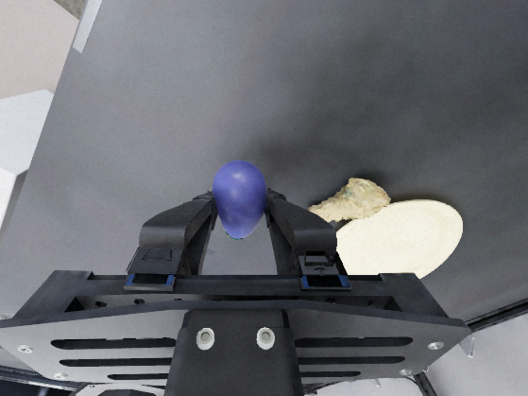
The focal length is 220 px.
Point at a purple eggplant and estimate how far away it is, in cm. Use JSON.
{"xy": [236, 205], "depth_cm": 13.8}
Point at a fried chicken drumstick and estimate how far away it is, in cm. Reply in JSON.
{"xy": [359, 201], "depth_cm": 21.6}
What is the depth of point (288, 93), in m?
0.19
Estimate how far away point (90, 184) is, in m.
0.23
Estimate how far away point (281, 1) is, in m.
0.15
